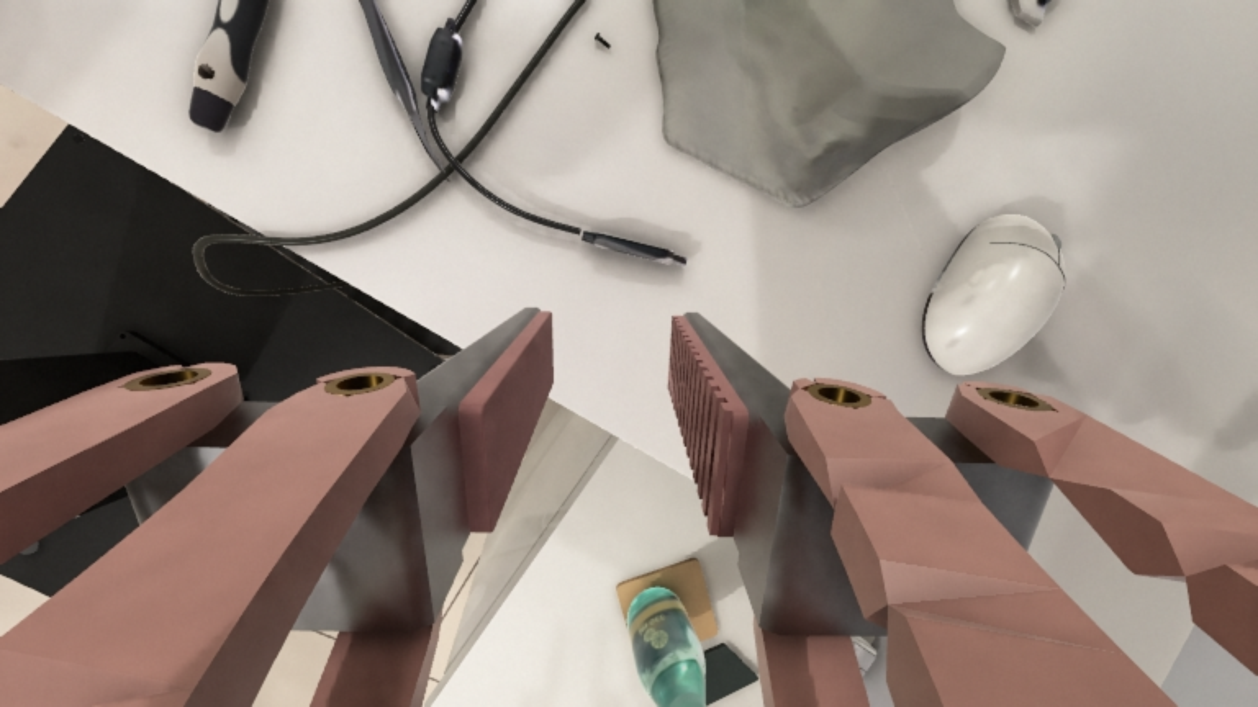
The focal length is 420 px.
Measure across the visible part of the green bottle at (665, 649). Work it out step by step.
Physical size ~ 6.5 cm
Edge pixels: (633, 656), (699, 643)
Apparent size = sqrt((699 - 633)**2 + (656 - 643)**2) = 67 px
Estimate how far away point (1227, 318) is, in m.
0.313
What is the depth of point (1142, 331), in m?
0.301
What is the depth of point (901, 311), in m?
0.268
